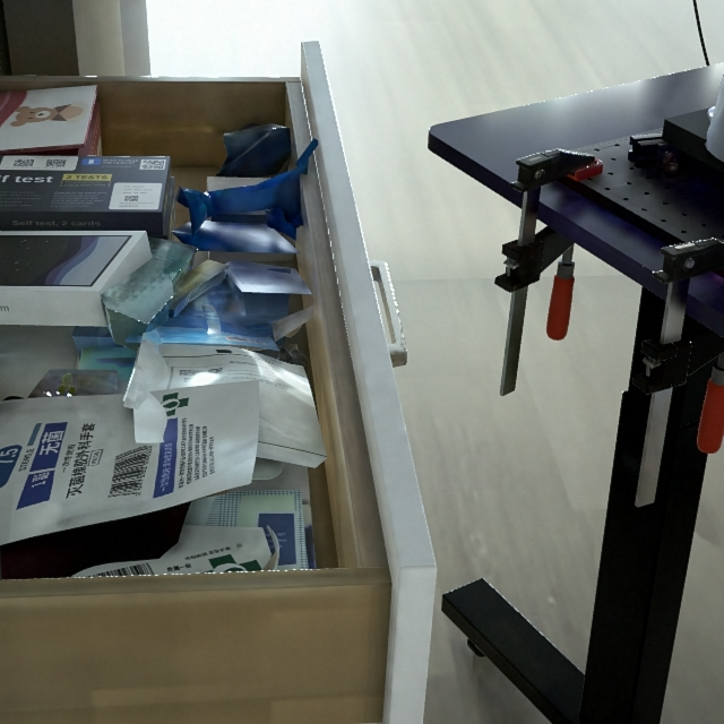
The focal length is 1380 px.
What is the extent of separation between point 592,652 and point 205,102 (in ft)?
2.433

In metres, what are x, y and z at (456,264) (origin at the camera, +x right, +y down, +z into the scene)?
(0.187, -0.193, 2.731)

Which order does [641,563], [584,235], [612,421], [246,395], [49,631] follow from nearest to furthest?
[49,631] < [246,395] < [584,235] < [641,563] < [612,421]

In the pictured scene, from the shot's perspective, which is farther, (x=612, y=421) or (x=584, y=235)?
(x=612, y=421)

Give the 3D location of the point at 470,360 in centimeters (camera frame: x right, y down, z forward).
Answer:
(19.0, -0.3, 243.4)

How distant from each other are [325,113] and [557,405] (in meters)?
1.220

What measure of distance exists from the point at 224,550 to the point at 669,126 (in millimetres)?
700

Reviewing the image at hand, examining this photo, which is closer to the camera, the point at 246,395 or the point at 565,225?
the point at 246,395

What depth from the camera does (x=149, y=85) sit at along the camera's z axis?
1.319 metres

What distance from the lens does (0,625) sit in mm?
714

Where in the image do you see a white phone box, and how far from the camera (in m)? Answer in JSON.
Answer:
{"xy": [62, 295], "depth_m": 0.989}

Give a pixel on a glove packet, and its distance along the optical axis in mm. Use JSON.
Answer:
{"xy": [152, 376], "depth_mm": 921}

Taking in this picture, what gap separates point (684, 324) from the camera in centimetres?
127.2

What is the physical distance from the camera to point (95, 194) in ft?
3.712

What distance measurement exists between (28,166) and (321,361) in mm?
362

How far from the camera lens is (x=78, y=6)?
137.0cm

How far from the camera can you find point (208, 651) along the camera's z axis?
0.739 metres

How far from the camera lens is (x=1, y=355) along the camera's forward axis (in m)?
1.022

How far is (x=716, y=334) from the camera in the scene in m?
1.176
